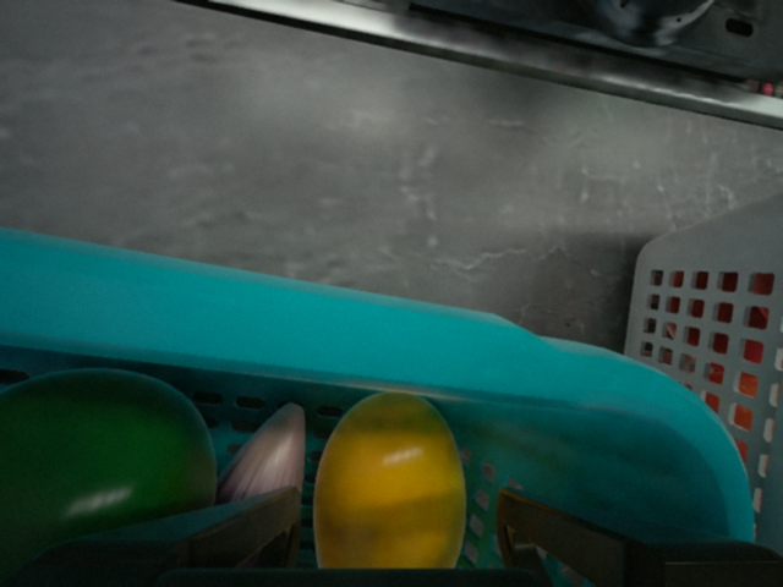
How far should I advance the hand so its fingertips are level with the spot at pixel (17, 12) (centimetres)?

About 2.0 cm along the axis.

how far till the fingertips are even with the spot at pixel (111, 234)
In centimetres, please.

About 2.9 cm along the axis.

How far should I advance the hand so its fingertips are level with the spot at pixel (616, 120) (centimetres)?

Roughly 7.8 cm.

Which way and how far, horizontally and vertically, to line the fingers up with the spot at pixel (616, 120) (centimetres)?

I'd say 10.2 cm right and 14.4 cm up.

